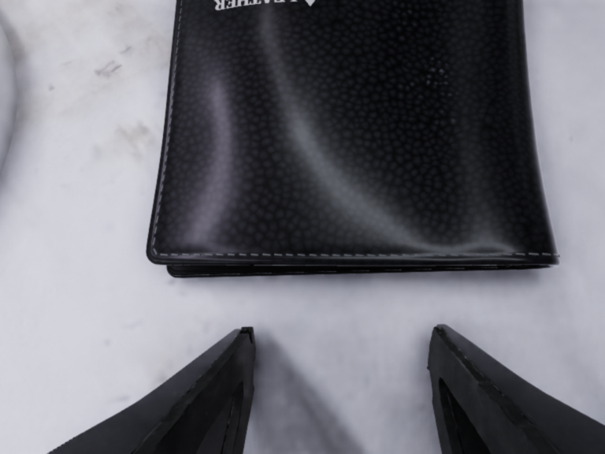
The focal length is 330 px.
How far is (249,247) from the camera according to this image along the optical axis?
3.54 inches

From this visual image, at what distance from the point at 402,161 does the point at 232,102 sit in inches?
2.07

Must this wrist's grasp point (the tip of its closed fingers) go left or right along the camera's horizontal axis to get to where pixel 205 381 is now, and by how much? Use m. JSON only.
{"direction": "left", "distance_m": 0.029}

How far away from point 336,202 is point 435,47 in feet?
0.19

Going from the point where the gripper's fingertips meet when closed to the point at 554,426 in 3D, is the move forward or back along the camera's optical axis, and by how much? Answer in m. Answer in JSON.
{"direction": "back", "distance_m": 0.050}

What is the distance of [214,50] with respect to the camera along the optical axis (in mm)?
106

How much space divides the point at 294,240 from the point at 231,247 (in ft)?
0.06

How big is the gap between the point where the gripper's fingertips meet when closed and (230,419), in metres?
0.03

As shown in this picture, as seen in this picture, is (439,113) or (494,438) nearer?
(494,438)

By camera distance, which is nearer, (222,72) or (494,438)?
(494,438)

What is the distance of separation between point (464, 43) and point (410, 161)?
1.66 inches

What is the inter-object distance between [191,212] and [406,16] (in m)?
0.09

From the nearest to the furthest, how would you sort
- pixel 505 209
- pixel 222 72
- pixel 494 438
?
1. pixel 494 438
2. pixel 505 209
3. pixel 222 72

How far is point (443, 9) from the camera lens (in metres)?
0.10

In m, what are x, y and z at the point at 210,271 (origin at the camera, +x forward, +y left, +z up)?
(0.101, 0.027, -0.013)

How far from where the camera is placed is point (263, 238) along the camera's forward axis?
0.295 feet

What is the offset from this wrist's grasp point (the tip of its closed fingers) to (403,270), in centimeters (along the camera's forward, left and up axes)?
(0.4, -2.0, 2.0)

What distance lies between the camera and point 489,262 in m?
0.08

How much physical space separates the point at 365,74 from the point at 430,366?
8.5 centimetres

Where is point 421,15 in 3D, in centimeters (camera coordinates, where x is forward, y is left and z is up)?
(10.0, -3.7, 6.6)

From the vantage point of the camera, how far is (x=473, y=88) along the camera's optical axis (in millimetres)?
93

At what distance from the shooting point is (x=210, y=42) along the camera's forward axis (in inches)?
4.24

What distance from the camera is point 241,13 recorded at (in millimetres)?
106

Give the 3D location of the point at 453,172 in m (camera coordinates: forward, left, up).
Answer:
(0.089, -0.042, 0.015)

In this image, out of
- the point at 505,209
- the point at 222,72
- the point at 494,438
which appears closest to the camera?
the point at 494,438

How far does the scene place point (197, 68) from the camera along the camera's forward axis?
0.11 metres
